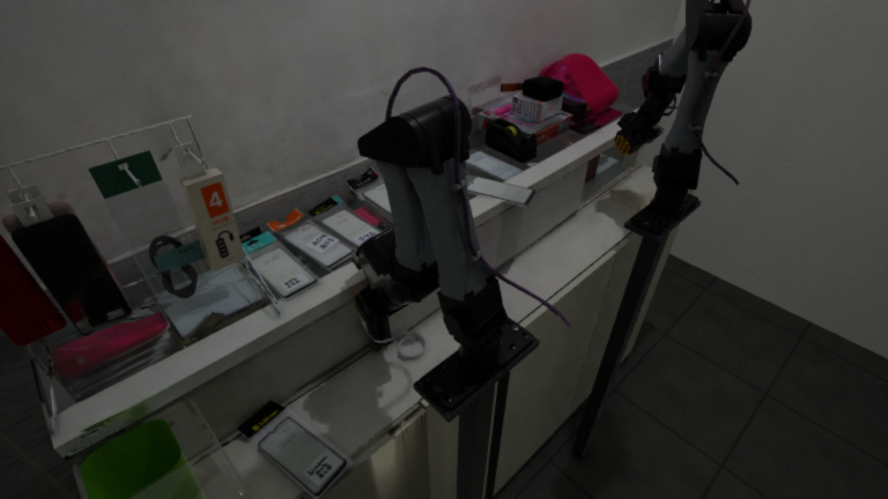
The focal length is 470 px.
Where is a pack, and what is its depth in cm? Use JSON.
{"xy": [289, 430], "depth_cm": 87.5}
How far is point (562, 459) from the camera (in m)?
1.75
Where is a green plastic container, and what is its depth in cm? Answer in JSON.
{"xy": [137, 471], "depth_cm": 71.7}
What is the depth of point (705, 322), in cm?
227.9
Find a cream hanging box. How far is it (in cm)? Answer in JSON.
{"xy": [207, 185], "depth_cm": 74.1}
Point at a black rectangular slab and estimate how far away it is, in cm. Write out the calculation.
Position in the image: (71, 255)
Opposite edges: (25, 201), (113, 324)
Apparent span = √((113 - 25)² + (324 - 201)²) = 151 px
True span ≈ 22.0 cm
Depth = focal length · true span / apparent span = 470 · 22.0 / 151 = 68.5 cm
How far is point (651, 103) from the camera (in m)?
1.17
